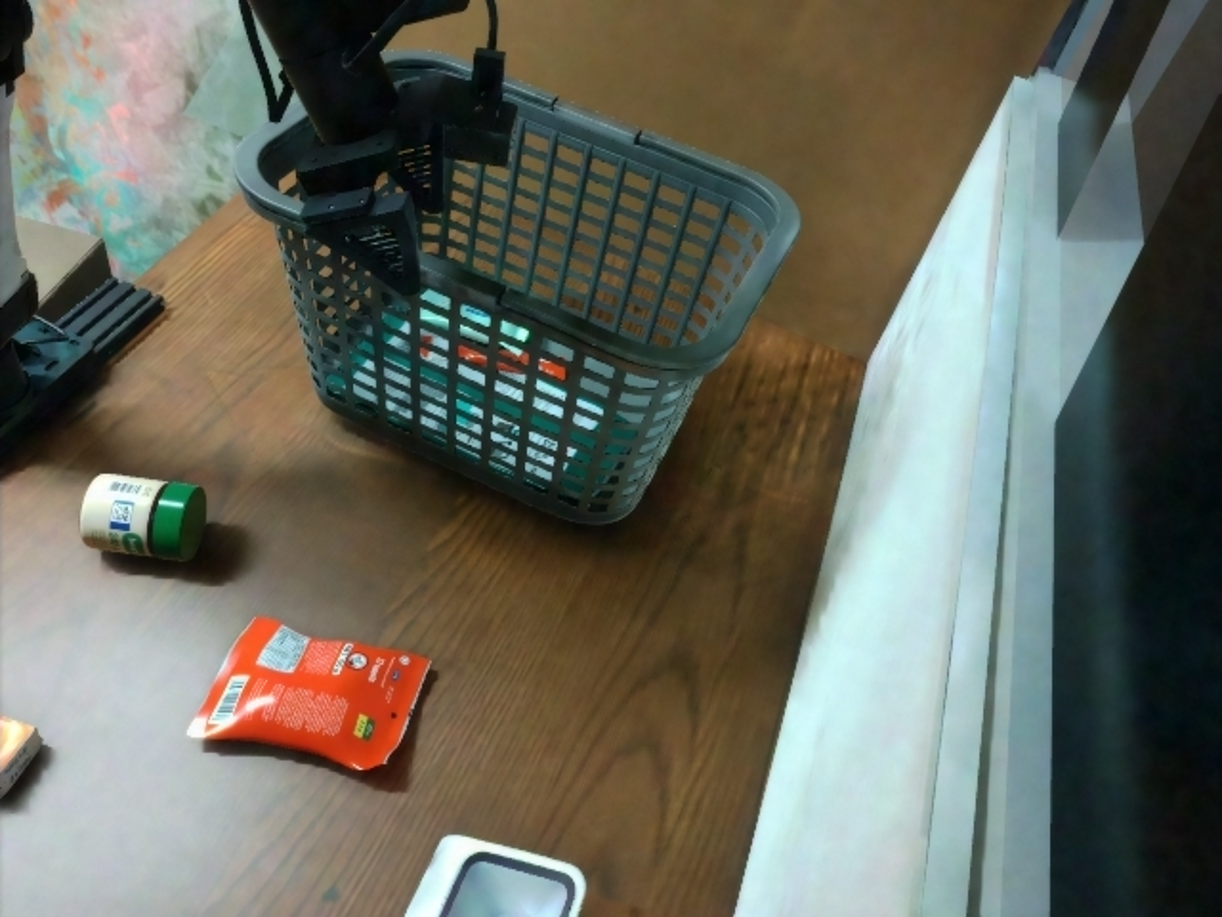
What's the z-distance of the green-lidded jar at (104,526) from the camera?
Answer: About 32.0 in.
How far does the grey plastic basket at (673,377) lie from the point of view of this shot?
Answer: About 29.1 in.
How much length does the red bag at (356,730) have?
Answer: About 6.1 in.
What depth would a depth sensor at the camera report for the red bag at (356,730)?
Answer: About 30.1 in.
